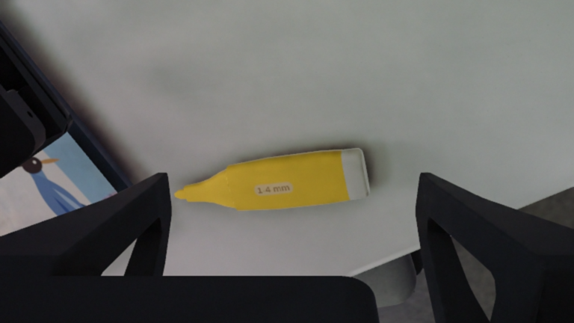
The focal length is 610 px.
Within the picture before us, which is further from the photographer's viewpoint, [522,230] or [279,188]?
[279,188]

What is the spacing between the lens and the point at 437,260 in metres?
0.16

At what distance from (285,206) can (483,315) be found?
167 mm

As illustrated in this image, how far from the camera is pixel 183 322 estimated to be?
0.302 ft

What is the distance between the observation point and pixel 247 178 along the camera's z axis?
12.06 inches

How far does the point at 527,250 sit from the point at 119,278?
2.67 inches

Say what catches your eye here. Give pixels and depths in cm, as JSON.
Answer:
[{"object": "yellow highlighter", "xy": [282, 189], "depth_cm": 30.4}]

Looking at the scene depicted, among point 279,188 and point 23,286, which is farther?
point 279,188

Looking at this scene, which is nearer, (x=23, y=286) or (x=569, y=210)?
(x=23, y=286)

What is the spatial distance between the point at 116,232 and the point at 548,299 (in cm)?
8.4

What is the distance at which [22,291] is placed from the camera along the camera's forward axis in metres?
0.10

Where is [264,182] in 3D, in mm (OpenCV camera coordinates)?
(-11, 11, 305)

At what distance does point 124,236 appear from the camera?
13.4 cm

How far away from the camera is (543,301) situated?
102 millimetres

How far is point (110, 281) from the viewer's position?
0.10m

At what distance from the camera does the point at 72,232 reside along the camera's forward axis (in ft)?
0.38

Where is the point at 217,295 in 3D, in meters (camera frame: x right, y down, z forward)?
(-0.011, 0.021, 0.095)
